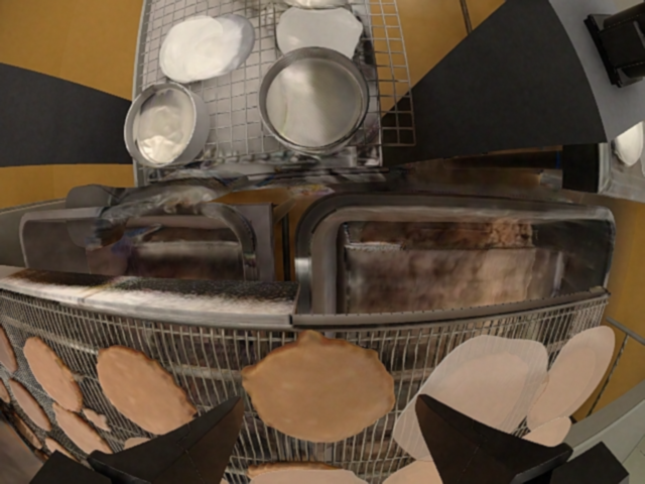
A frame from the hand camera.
**How much more forward travel do the fingers need to be level with the translucent disc at (598, 342)?**
2.9 cm

**Does reaching the patty at (346, 380) mean moving the hand left or right?**
right

**How big is the sideways gap from the hand to the translucent disc at (598, 342), and which way?**
right 24.1 cm

**Point (598, 134) right of the gripper?**
yes

